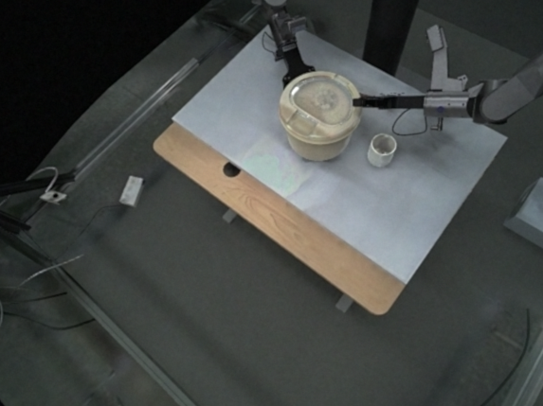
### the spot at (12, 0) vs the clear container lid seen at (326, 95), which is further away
the spot at (12, 0)

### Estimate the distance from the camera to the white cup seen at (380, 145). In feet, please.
3.1 feet

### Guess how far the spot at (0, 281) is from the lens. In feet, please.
5.3 feet

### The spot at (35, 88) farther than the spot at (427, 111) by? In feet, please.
3.0 feet

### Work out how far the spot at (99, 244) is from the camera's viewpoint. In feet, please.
5.4 feet

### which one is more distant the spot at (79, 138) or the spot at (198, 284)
the spot at (79, 138)

